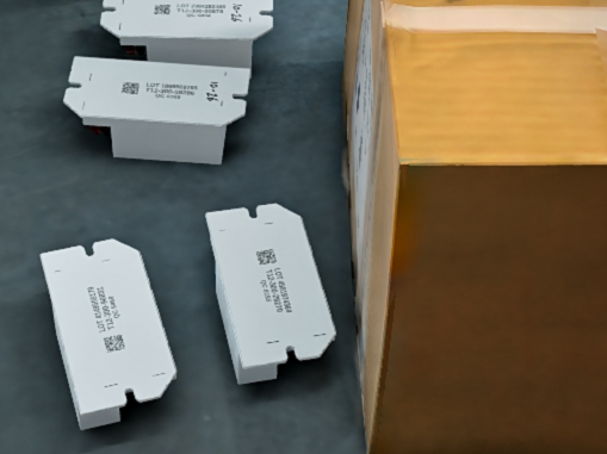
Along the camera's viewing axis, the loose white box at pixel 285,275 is 60.2 cm out.
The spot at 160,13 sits 71.0 cm from the camera.
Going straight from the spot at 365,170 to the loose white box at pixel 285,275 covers 5.7 cm.
